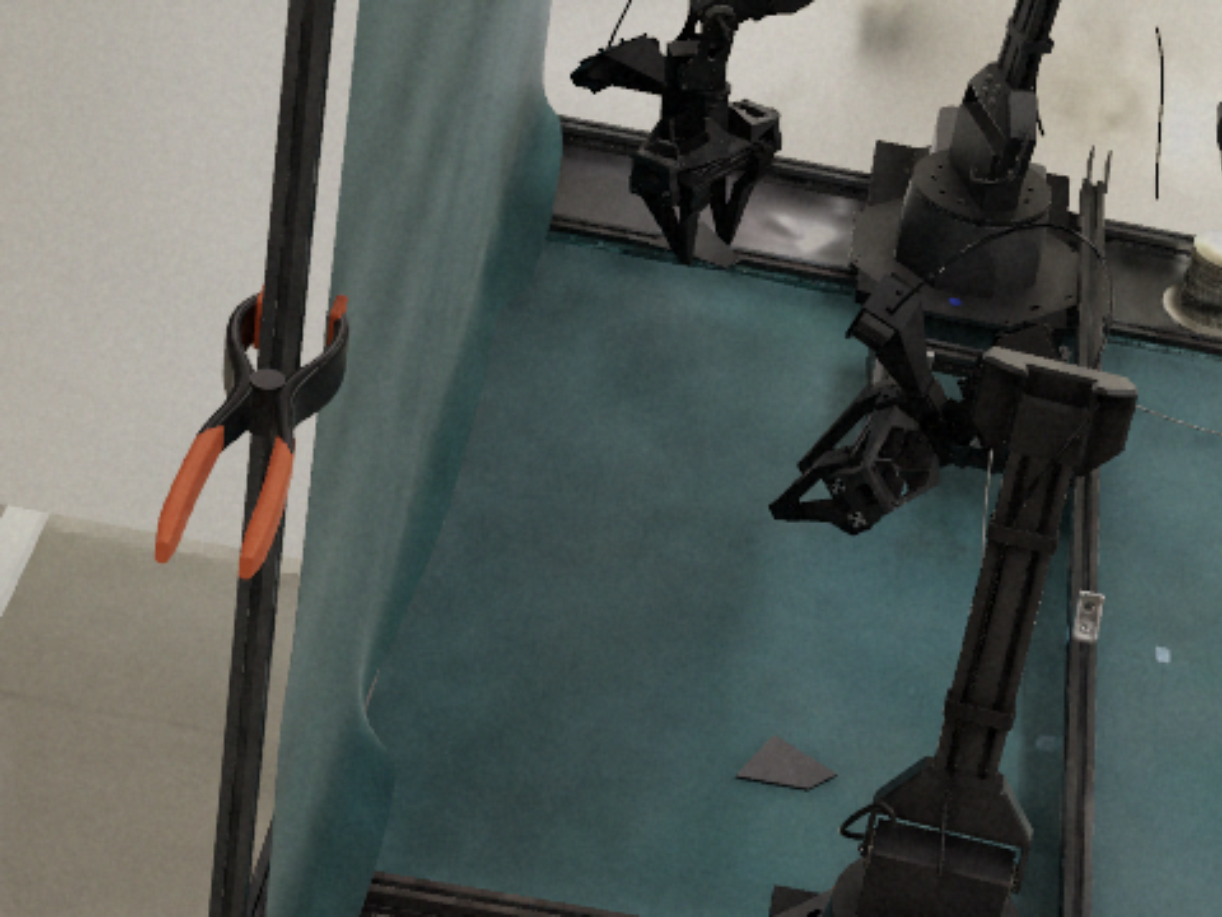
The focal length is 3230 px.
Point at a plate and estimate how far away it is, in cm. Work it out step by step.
Pixel: (798, 765)
Edges: (751, 757), (834, 771)
Size in the image = sqrt((834 - 751)^2 + (771 - 757)^2) = 84 px
Physical size ≈ 6.1 cm
Depth = focal length * physical size / size in the image = 3230 * 6.1 / 84 = 234.6 cm
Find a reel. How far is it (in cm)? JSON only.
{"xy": [1205, 286], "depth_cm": 287.8}
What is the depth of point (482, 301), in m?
2.69
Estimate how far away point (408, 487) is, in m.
2.37
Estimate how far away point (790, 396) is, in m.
2.70
